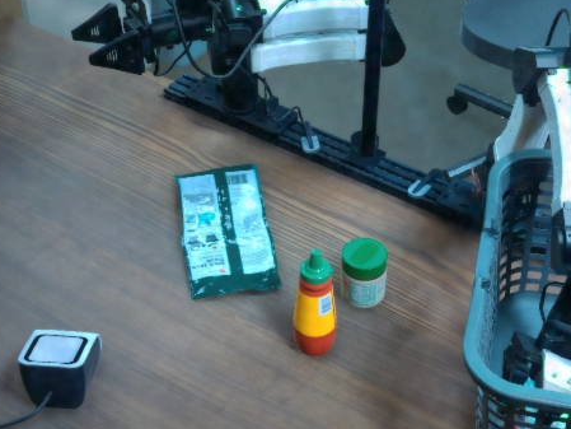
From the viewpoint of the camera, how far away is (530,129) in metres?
1.729

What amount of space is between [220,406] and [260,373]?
79 millimetres

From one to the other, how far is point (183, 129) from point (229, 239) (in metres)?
0.311

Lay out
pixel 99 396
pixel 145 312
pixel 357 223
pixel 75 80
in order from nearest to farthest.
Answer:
1. pixel 99 396
2. pixel 145 312
3. pixel 357 223
4. pixel 75 80

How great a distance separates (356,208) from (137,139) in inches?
16.00

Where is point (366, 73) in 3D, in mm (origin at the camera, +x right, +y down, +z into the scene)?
(127, -220, 1959)

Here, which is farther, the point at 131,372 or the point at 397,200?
the point at 397,200

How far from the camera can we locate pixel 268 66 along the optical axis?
82.80 inches

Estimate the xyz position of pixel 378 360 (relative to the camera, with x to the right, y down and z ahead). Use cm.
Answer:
(13.2, 20.8, 178.6)

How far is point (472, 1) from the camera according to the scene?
115.90 inches

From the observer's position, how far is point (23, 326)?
6.034ft

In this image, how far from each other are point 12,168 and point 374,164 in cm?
60.0

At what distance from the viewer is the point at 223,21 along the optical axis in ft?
6.576

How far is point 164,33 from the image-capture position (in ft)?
6.592

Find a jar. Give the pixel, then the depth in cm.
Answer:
(369,290), 183.1 cm

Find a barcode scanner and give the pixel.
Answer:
(42,359)

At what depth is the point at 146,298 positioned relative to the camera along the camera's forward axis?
1.879m

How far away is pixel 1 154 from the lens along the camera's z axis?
2127 mm

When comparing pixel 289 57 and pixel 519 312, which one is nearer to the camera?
pixel 519 312
